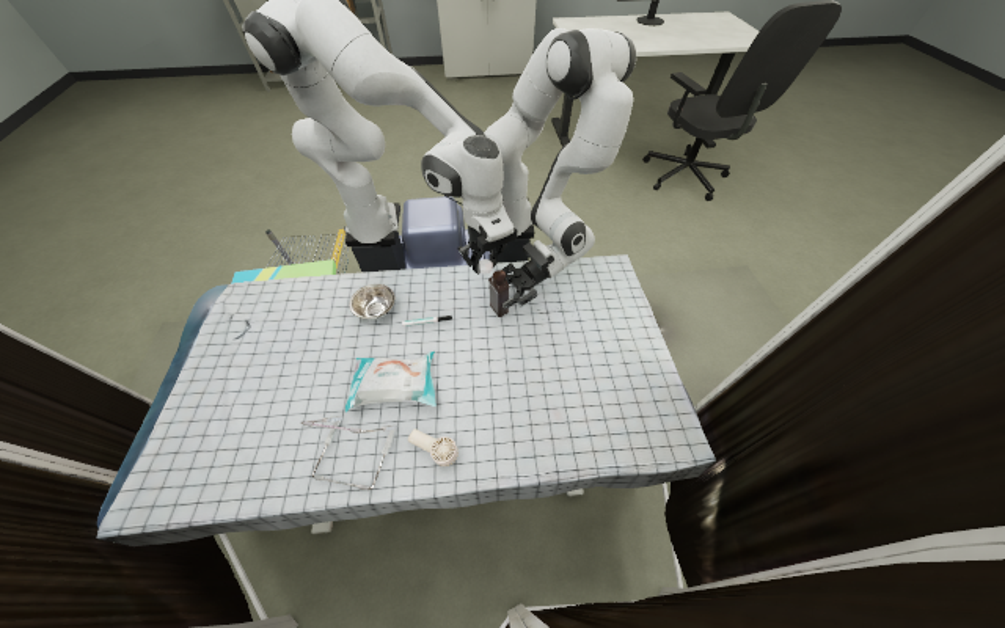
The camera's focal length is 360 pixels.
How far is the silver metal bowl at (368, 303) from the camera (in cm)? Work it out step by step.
Physical size ≈ 13.1 cm
Edges: (352, 312), (392, 292)
Apparent size = √((392 - 352)² + (312 - 292)²) = 45 px
Depth = focal length · physical size / apparent size = 360 · 13.1 / 45 = 104.8 cm
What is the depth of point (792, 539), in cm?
65.9
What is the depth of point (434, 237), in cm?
132.7
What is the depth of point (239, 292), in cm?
116.3
